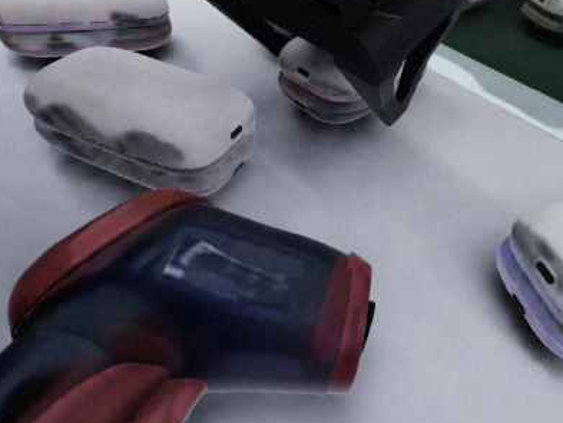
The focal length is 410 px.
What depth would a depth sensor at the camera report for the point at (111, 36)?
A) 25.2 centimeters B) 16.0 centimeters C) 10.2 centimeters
A

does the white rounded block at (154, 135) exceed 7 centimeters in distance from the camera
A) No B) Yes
B

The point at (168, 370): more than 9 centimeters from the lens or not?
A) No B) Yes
B

